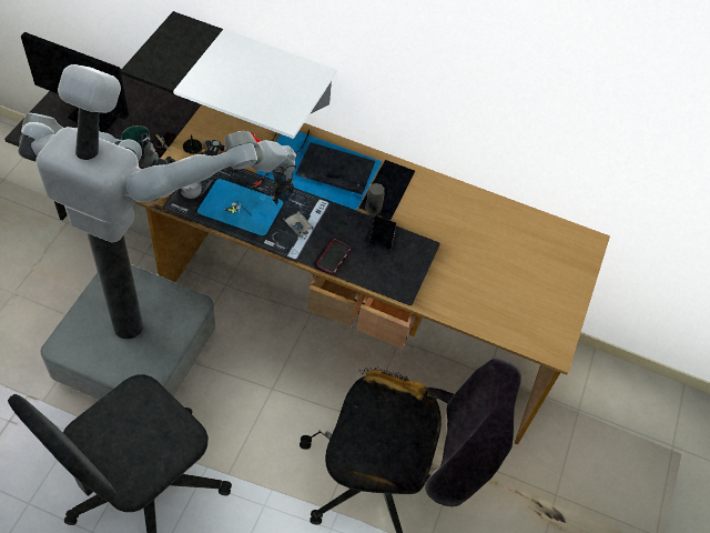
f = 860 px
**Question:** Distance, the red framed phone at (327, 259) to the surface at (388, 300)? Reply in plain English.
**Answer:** My estimate is 0.3 metres.

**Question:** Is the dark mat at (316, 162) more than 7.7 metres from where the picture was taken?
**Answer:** No

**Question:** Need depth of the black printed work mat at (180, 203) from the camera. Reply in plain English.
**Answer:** Roughly 3.5 metres from the viewpoint.

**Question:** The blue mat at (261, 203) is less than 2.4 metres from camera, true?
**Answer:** No

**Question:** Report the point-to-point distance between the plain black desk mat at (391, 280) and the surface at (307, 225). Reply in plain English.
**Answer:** Roughly 0.4 metres.

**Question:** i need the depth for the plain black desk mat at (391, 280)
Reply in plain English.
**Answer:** It's roughly 3.3 metres from the lens.

